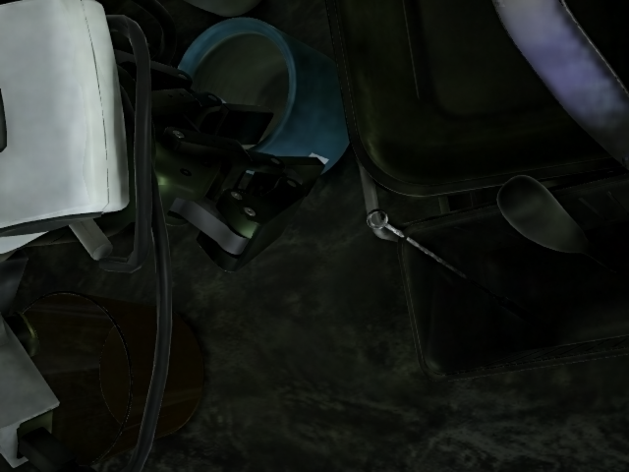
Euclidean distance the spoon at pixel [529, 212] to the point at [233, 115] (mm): 200
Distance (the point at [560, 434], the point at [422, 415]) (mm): 79
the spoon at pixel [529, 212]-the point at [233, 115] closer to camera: spoon at pixel [529, 212]
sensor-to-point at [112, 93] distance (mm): 239
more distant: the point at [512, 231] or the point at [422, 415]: point at [422, 415]
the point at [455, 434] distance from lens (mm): 472
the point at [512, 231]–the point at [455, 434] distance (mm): 156
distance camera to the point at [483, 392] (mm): 467
